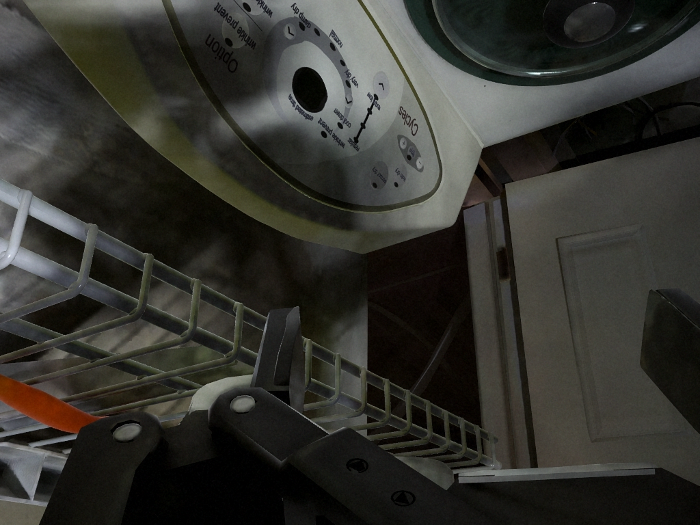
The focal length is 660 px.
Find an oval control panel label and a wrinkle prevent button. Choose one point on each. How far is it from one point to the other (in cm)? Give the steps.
Oval control panel label: pixel (376, 173), depth ~ 50.5 cm
Wrinkle prevent button: pixel (236, 31), depth ~ 38.1 cm
Gap in the image plane ~ 10.8 cm
Depth gap = 50.5 - 38.1 = 12.4 cm
Distance = sqrt(gap in the image plane**2 + depth gap**2) = sqrt(10.8**2 + 12.4**2) = 16.4 cm
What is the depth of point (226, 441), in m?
0.107
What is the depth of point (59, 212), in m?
0.221
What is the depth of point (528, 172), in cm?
190.3
